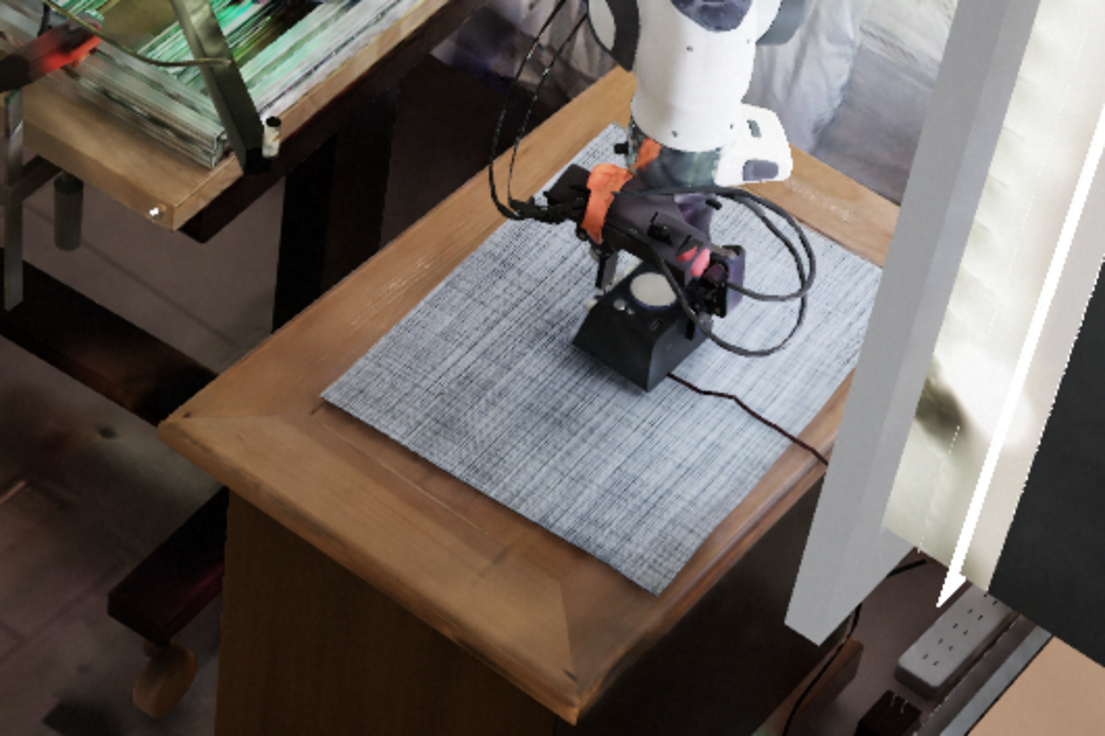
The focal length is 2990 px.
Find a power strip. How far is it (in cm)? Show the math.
Pixel: (962, 633)
Endpoints: (934, 623), (971, 660)
Apparent size = sqrt((971 - 934)^2 + (660 - 623)^2) = 52 px
True size: about 5.6 cm
Distance from the camera = focal length * true size / apparent size = 2990 * 5.6 / 52 = 322.0 cm
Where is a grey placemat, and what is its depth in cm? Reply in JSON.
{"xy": [504, 342], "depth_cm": 252.2}
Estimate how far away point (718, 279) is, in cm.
231.6
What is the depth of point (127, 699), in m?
2.99
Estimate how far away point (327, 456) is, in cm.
240.4
